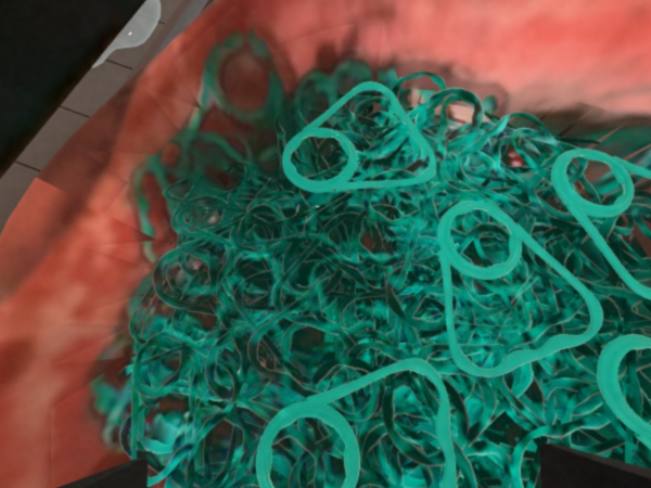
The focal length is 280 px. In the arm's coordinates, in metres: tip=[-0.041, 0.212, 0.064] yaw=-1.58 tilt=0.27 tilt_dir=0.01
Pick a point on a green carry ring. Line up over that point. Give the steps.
Green carry ring: at (444, 239)
Spot straight below the gripper: (339, 433)
Error right in the image ≈ 0.042 m
Error up in the image ≈ 0.065 m
Image right, in the arm's axes = (cos(yaw), sin(yaw)) = (cos(-1.58), sin(-1.58)) = (-0.009, -1.000)
Image up, in the arm's axes = (-sin(yaw), cos(yaw)) = (1.000, -0.009)
Move = error right × image right + error up × image up = 0.042 × (-0.009, -1.000) + 0.065 × (1.000, -0.009) = (0.065, -0.043) m
Target = tip + move = (-0.041, 0.212) + (0.065, -0.043) = (0.024, 0.169) m
Distance to move = √(0.065² + (-0.043)²) = 0.078 m
Lined up before the move (within 0.02 m)? 0.078 ≥ 0.02, so no
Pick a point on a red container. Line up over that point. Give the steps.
Red container: at (617, 10)
Spot straight below the gripper: (339, 433)
Error right in the image ≈ 0.121 m
Error up in the image ≈ 0.161 m
Image right, in the arm's axes = (cos(yaw), sin(yaw)) = (cos(-1.58), sin(-1.58)) = (-0.009, -1.000)
Image up, in the arm's axes = (-sin(yaw), cos(yaw)) = (1.000, -0.009)
Move = error right × image right + error up × image up = 0.121 × (-0.009, -1.000) + 0.161 × (1.000, -0.009) = (0.160, -0.122) m
Target = tip + move = (-0.041, 0.212) + (0.160, -0.122) = (0.119, 0.090) m
Distance to move = √(0.160² + (-0.122)²) = 0.201 m
Lined up before the move (within 0.02 m)? 0.201 ≥ 0.02, so no
